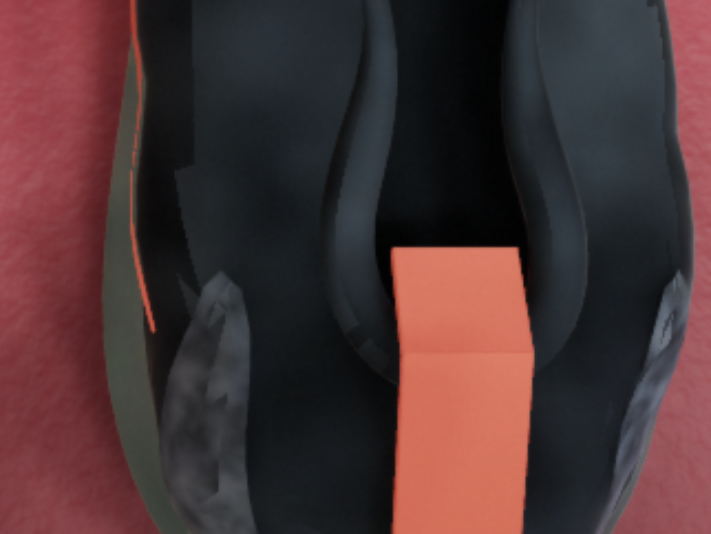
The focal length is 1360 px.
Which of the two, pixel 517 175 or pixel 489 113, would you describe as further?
pixel 489 113

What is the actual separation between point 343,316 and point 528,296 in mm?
25

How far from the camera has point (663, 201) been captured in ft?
0.640

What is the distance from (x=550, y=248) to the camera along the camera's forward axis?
183 millimetres

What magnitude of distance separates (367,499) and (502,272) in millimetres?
35

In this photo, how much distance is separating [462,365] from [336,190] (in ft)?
0.093

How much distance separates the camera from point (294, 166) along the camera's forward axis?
0.184 meters

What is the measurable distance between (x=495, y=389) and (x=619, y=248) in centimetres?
2.8

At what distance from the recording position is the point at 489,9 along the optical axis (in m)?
0.216

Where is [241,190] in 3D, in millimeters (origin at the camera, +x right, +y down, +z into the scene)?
(-16, -10, 185)

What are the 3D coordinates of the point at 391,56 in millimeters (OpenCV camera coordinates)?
(5, -28, 182)

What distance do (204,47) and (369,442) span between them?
5.8cm

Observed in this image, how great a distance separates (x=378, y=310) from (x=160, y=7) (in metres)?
0.054

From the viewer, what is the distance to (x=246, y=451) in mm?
185

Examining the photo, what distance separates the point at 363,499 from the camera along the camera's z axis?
0.600 ft

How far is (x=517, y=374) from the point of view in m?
0.176

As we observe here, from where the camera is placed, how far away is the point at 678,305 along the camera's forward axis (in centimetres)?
19.6

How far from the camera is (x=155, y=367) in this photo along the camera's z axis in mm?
199

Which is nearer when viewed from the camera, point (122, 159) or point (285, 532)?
point (285, 532)

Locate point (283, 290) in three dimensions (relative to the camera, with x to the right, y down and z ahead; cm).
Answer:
(-1.0, 0.3, 18.5)
